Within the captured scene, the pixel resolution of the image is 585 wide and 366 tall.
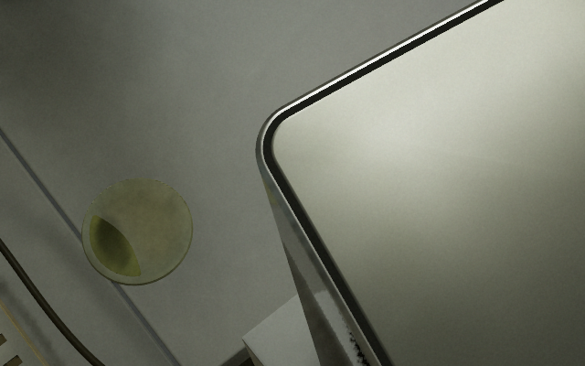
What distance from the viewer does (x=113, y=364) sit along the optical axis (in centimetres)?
112.4

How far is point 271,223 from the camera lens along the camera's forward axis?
1148 mm

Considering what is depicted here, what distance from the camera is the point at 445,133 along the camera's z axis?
645 mm

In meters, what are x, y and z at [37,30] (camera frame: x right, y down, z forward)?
(-0.184, -0.110, 1.211)

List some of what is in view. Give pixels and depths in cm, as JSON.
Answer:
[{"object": "black power cord", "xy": [56, 317], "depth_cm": 107.6}]

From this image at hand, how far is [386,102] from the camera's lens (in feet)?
2.136

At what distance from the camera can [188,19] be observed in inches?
47.38

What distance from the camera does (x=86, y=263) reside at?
115.0cm

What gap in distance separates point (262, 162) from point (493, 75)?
9.6 cm

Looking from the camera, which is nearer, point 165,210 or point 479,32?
point 479,32

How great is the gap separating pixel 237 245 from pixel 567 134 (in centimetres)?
52.8

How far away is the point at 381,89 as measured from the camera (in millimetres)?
653

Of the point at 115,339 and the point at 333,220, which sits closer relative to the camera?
the point at 333,220

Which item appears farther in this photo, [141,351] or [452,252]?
[141,351]

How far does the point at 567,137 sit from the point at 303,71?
1.820 feet

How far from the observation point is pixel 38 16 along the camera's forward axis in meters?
1.214

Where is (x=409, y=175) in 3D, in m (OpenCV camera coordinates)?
(0.045, -0.003, 0.640)

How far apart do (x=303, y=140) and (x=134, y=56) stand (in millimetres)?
566
